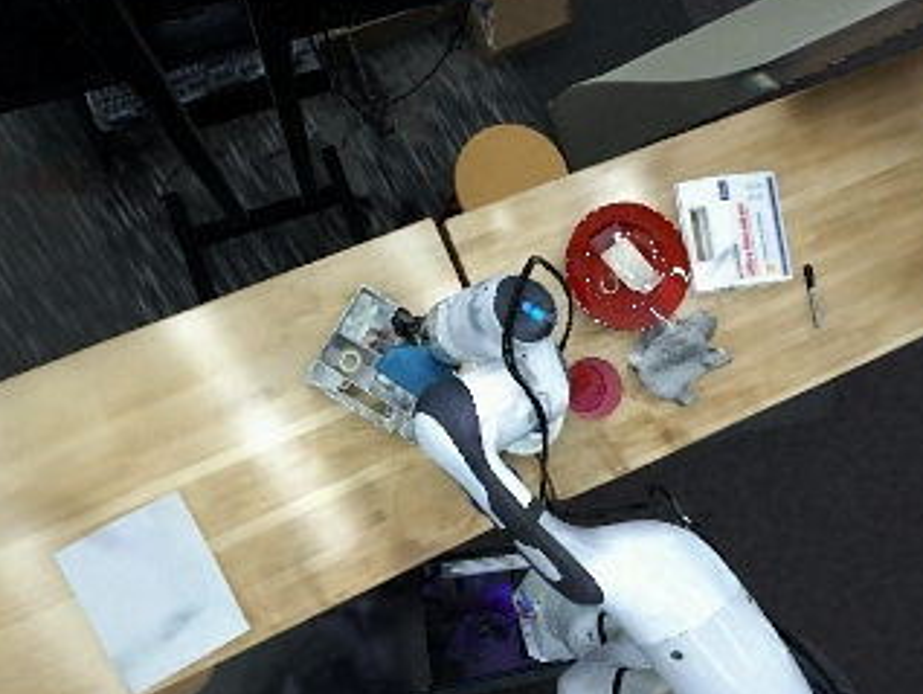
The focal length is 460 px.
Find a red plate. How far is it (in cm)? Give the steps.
Position in the image: (669, 242)
Edges: (582, 220), (672, 311)
Size in pixels = √((672 − 582)² + (311 − 220)²) = 128 px
Physical size ≈ 25.5 cm
Distance from the camera = focal length × physical size ÷ size in pixels = 460 × 25.5 ÷ 128 = 91.6 cm
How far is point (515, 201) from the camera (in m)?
0.92
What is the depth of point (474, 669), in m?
1.08
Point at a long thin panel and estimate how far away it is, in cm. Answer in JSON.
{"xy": [878, 15], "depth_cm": 81.3}
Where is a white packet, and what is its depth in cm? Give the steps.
Position in the image: (622, 248)
Edges: (603, 232), (647, 289)
Size in pixels = √((647 − 603)² + (289 − 232)²) = 72 px
Physical size ≈ 14.5 cm
Distance from the camera = focal length × physical size ÷ size in pixels = 460 × 14.5 ÷ 72 = 92.6 cm
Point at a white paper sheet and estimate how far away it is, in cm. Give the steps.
Position in the image: (137, 611)
Edges: (114, 520), (191, 663)
Size in pixels = √((191 − 114)² + (663 − 520)²) = 162 px
Physical size ≈ 28.3 cm
Distance from the camera = focal length × physical size ÷ size in pixels = 460 × 28.3 ÷ 162 = 80.4 cm
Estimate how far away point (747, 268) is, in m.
0.94
